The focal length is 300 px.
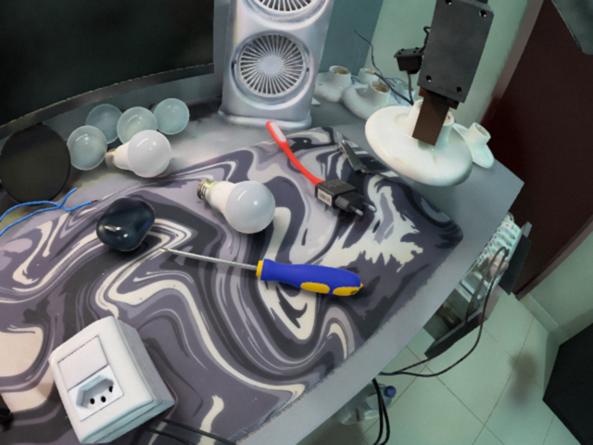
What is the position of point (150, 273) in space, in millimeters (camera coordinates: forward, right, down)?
(254, -137, 48)

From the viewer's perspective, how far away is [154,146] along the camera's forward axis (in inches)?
12.07

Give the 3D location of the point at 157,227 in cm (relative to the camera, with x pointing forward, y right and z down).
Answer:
(29.2, -14.8, 0.5)

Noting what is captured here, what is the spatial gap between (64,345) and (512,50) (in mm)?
1535

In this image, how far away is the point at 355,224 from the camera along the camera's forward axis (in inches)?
13.52

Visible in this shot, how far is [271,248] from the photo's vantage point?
11.76 inches

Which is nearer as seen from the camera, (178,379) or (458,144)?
(178,379)

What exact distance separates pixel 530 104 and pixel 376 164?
3.550ft

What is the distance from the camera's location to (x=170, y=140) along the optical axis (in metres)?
0.405

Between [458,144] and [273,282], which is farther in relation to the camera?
[458,144]

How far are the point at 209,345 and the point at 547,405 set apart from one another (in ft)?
5.226

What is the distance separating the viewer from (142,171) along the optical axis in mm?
314

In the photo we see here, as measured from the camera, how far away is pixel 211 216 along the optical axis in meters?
0.316

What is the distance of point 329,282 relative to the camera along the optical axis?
0.842 feet

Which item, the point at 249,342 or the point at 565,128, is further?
the point at 565,128

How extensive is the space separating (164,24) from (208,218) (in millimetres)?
254

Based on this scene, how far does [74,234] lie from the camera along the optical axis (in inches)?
10.31
